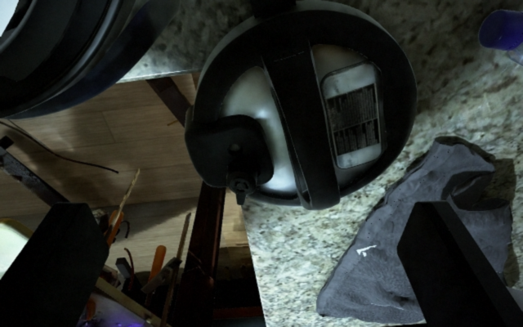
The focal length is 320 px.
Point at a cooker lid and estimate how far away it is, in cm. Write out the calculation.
Location: (341, 91)
Endpoints: (195, 96), (415, 113)
Apparent span = √((415 − 195)² + (113 − 96)²) = 221 px
Actual span ≈ 20.8 cm
Depth = focal length × actual span / apparent span = 320 × 20.8 / 221 = 30.1 cm
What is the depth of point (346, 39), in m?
0.257
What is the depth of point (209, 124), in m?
0.299
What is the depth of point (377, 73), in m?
0.279
